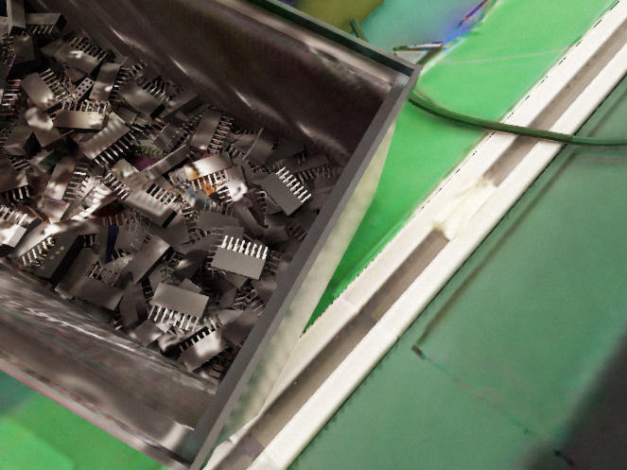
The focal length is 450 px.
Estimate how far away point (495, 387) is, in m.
0.243
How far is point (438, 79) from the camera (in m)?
0.295
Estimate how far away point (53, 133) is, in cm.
19.6
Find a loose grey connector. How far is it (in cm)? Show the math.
Pixel: (188, 304)
Endpoints: (151, 299), (205, 315)
Apparent span = √((205 − 151)² + (315 − 299)²) = 56 px
True span ≈ 2.2 cm
Depth = focal length × true span / apparent span = 450 × 2.2 / 56 = 17.7 cm
